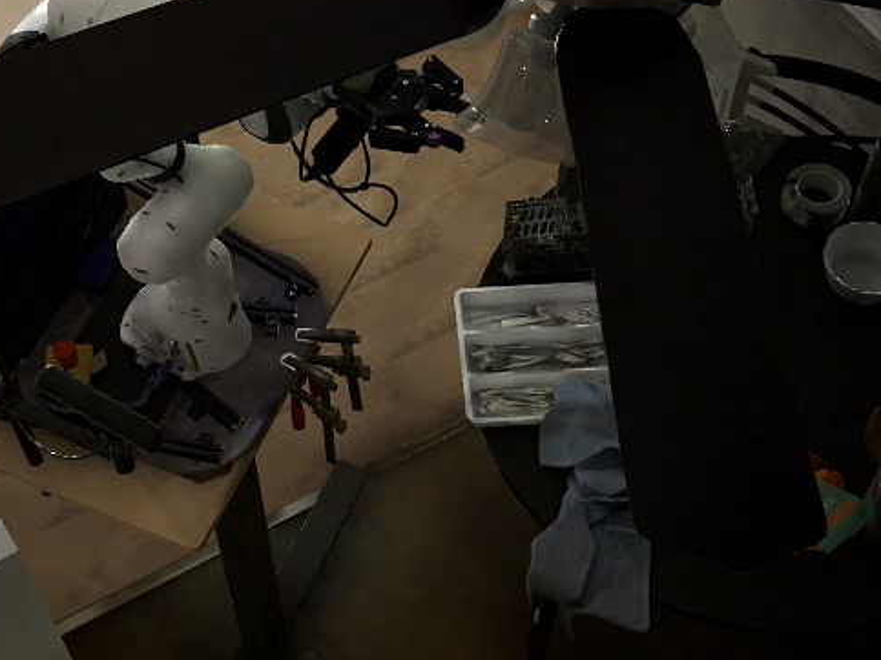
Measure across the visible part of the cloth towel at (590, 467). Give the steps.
Actual size: about 42.2 cm
Endpoints: (587, 614), (593, 381)
Apparent size = sqrt((593 - 587)^2 + (614 - 381)^2) = 233 px
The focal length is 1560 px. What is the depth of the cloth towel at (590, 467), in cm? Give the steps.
Depth = focal length * actual size / apparent size = 1560 * 42.2 / 233 = 282.5 cm
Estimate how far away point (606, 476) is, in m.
2.654
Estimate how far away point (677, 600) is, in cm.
257.7
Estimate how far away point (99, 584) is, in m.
3.475
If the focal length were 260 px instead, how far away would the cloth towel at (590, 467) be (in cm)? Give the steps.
Depth = focal length * actual size / apparent size = 260 * 42.2 / 233 = 47.1 cm
